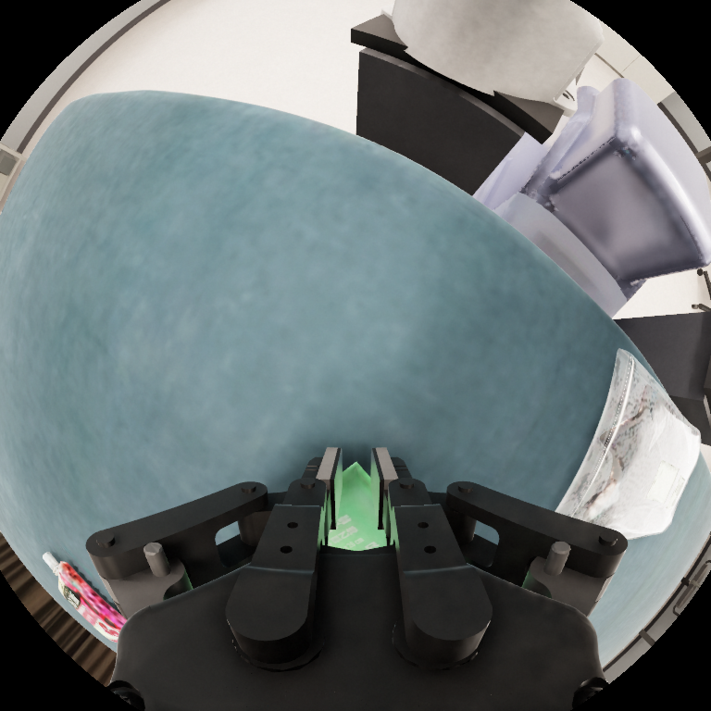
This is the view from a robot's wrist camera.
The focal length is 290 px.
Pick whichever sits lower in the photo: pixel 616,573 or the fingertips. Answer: In the photo, pixel 616,573 appears lower than the fingertips.
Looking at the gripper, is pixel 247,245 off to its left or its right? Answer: Hmm, left.
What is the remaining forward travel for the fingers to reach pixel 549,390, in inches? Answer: Approximately 0.7 in.
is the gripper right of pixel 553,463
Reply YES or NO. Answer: NO.
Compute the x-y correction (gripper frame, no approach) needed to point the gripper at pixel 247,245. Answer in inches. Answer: Shift 2.2 in left and 4.3 in up.
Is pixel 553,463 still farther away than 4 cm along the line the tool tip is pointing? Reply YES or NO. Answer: NO.
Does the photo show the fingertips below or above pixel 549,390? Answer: The fingertips appear below pixel 549,390 in the photo.
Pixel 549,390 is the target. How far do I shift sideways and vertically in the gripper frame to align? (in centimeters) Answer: Shift 11.2 cm right and 3.2 cm up.
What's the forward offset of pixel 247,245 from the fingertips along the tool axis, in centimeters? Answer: Estimated 1.4 cm.
